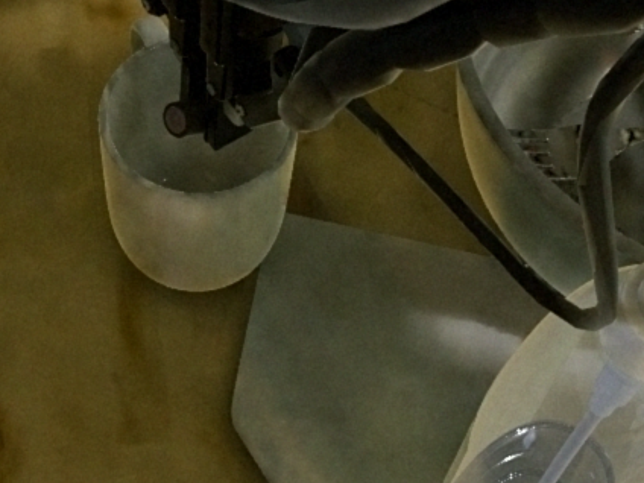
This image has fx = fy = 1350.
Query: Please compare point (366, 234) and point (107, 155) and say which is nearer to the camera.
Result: Point (107, 155)
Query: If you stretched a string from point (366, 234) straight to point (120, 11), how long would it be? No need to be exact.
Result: 18 cm
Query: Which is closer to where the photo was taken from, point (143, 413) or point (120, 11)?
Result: Point (143, 413)
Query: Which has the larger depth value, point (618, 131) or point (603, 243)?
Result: Point (618, 131)
